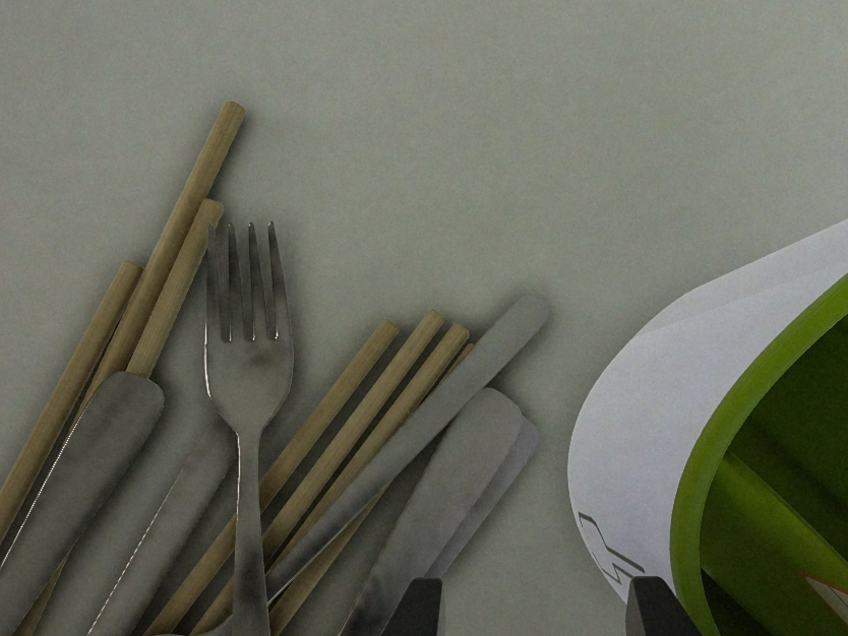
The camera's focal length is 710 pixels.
> fingertips to the silver fork located at <232, 383> under 0.08 metres? True or false?
false
> fingertips to the chopstick located at <192, 250> under 0.11 metres? True or false?
false
> fingertips to point <785, 364> under 0.02 metres? True or false?
false
> fingertips to point <86, 97> under 0.5 metres? True or false?
true
> fingertips to point <227, 114> under 0.1 metres? True or false?
false
